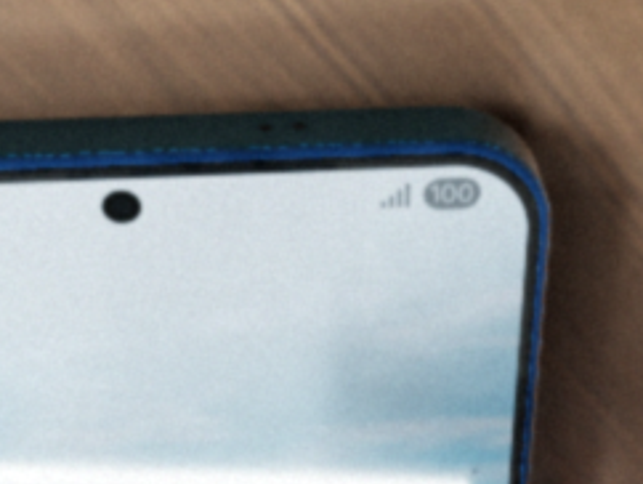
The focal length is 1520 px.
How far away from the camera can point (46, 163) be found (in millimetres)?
132

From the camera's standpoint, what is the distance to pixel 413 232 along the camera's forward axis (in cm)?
13.8

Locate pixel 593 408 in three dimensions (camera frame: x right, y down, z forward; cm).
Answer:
(3.0, 1.8, 16.5)

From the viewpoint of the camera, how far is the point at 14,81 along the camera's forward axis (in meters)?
0.137

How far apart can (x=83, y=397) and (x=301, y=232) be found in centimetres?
2.7

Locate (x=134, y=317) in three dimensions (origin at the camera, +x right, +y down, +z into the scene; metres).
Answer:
(-0.017, 0.007, 0.141)

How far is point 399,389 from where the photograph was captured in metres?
0.148

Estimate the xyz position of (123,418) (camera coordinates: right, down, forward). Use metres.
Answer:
(-0.019, 0.017, 0.148)

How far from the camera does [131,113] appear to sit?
0.140 m

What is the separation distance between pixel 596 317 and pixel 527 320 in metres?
0.017

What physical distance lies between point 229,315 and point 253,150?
1.7 centimetres

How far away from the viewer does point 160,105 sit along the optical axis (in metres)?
0.140

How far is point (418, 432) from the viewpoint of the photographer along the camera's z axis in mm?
151

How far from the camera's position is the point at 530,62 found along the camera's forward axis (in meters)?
0.141

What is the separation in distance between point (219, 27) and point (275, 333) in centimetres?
2.9

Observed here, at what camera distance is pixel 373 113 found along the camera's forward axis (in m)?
0.138
